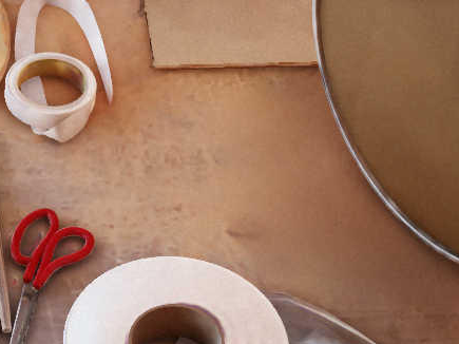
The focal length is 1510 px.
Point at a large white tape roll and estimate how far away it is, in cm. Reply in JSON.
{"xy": [227, 301], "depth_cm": 145.4}
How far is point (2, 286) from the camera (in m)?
1.505
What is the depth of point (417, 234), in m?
1.573
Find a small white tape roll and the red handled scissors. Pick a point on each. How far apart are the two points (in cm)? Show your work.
Small white tape roll: pixel (33, 111), depth ≈ 165.2 cm
Red handled scissors: pixel (29, 307), depth ≈ 149.5 cm
Gap across the image ≈ 20.6 cm
Depth gap = 165.2 - 149.5 = 15.7 cm
Straight-line distance = sqrt(gap across the image^2 + depth gap^2) = sqrt(20.6^2 + 15.7^2) = 25.9 cm
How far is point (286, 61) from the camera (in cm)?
174.4
